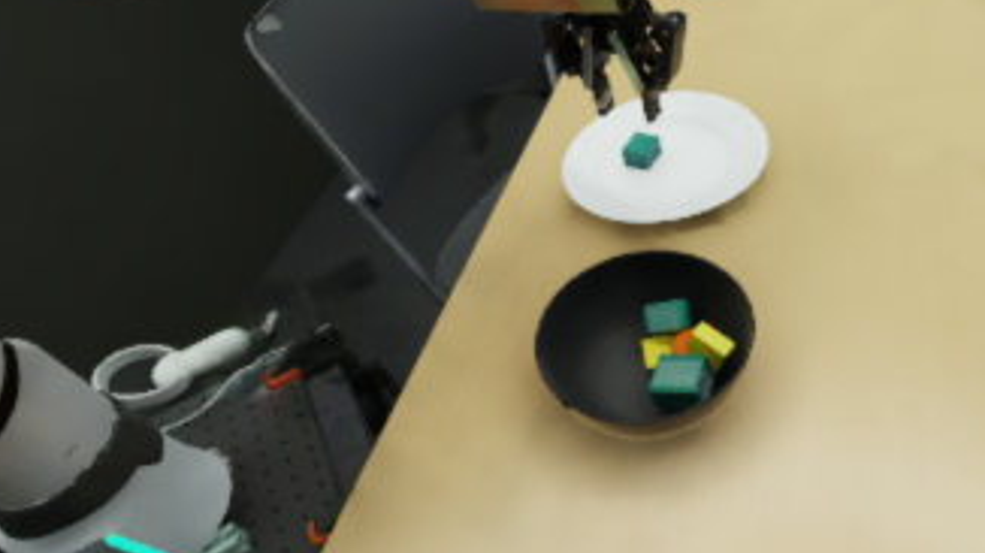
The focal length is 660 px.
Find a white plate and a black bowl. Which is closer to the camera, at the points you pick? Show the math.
White plate: at (693, 152), depth: about 74.4 cm
Black bowl: at (587, 361), depth: about 58.1 cm
Depths: 58.1 < 74.4
Closer to the camera: black bowl
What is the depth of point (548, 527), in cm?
49.8
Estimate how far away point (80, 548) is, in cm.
55.1
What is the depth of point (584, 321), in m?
0.587
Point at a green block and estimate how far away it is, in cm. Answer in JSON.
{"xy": [669, 385], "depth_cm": 51.6}
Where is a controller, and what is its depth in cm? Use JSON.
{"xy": [225, 342], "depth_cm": 82.3}
